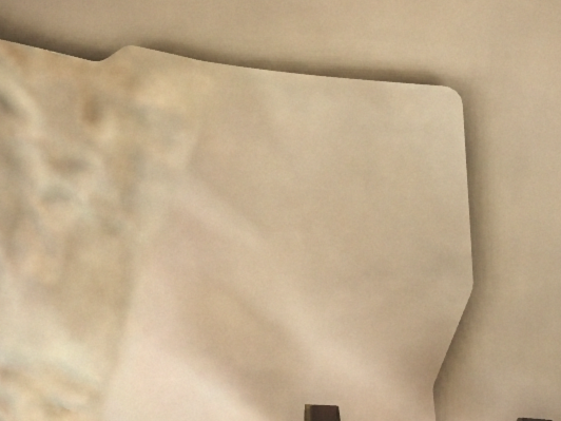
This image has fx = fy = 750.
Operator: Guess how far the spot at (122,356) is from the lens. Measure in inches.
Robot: It's roughly 7.1in from the lens.
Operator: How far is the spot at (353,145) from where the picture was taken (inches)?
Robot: Close to 6.7in.
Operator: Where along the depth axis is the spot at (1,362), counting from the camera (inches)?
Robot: Estimated at 7.2in.
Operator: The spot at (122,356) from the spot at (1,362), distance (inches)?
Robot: The distance is about 1.2in.
